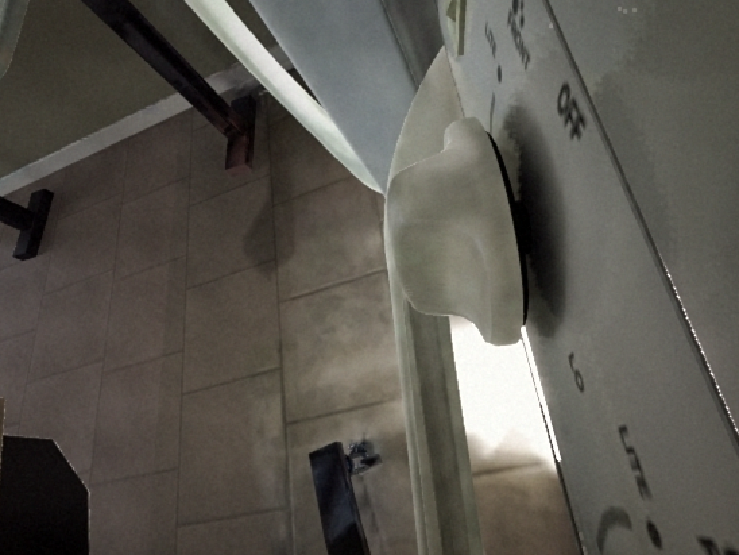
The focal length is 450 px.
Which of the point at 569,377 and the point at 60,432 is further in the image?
the point at 60,432

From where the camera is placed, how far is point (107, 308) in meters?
1.429

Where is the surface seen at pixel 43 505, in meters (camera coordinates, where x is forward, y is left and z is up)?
(0.352, 0.250, -0.175)

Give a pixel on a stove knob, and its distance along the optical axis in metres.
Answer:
(459, 205), 0.079 metres

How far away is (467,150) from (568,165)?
1.8 centimetres

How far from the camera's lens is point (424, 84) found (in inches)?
7.42

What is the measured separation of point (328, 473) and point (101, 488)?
2.417 ft

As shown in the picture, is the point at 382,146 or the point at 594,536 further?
the point at 382,146

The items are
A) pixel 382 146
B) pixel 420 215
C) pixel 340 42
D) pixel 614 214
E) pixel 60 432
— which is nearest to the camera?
pixel 614 214

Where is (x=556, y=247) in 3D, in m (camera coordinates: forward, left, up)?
(0.081, -0.034, 0.005)

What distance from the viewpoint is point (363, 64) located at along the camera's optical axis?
22.9 centimetres

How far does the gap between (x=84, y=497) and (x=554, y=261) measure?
447 millimetres

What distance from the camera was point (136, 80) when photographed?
1.530 metres

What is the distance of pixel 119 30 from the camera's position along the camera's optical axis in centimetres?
106.6

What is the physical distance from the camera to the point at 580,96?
0.064 meters

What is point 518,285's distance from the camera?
7.9 cm

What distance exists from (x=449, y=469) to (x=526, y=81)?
0.116 metres

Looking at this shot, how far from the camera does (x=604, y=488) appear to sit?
0.076 metres
